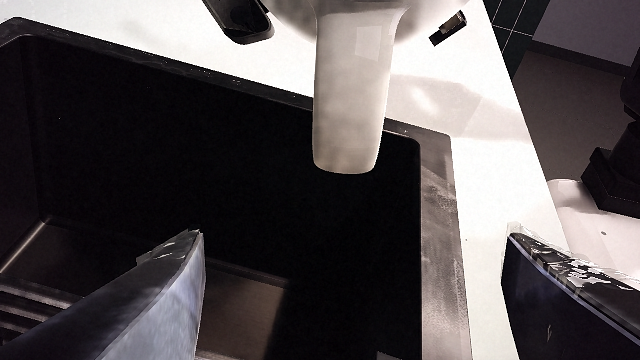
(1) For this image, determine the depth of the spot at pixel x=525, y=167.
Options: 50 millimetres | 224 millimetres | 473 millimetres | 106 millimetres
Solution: 473 millimetres
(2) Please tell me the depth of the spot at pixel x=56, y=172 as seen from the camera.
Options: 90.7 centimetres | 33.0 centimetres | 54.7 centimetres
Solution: 54.7 centimetres
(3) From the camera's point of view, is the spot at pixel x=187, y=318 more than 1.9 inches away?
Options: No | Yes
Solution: Yes
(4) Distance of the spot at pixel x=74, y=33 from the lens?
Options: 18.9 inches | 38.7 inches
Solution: 18.9 inches
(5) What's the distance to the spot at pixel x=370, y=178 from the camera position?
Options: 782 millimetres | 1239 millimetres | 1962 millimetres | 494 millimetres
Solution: 494 millimetres
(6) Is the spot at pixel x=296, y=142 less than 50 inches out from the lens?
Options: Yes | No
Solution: Yes
